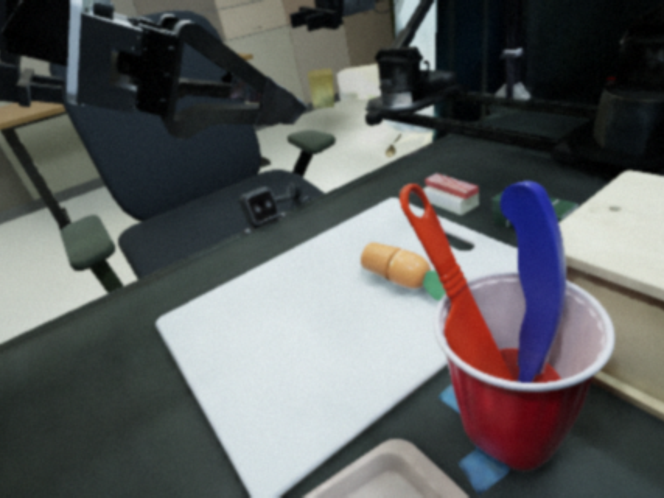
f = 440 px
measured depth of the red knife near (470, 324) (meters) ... 0.280
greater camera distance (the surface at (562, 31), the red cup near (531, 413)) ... surface at (562, 31)
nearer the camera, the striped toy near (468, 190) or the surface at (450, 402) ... surface at (450, 402)
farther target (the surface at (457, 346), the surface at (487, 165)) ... surface at (487, 165)
